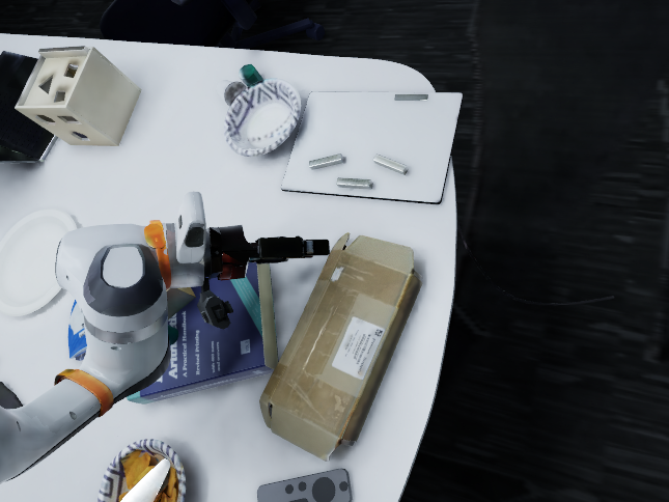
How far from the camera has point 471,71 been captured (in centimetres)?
186.2

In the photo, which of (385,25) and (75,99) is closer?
(75,99)

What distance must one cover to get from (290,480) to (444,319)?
12.22 inches

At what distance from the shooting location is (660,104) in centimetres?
159.5

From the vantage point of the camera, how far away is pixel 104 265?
26.41 inches

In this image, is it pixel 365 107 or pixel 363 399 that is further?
pixel 365 107

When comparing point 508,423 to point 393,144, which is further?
point 508,423

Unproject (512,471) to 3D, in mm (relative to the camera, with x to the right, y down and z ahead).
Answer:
(438, 541, 1401)

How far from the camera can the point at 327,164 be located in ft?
3.18

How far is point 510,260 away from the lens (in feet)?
5.21

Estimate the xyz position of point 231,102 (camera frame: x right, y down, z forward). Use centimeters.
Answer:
(-19.5, -28.3, 109.1)

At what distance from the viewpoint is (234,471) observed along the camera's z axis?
2.785ft

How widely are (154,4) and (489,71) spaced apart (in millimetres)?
1106

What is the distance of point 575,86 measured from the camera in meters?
1.71

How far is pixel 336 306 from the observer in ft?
2.73

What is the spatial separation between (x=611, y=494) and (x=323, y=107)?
109.0 cm

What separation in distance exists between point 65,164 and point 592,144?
1.38 m
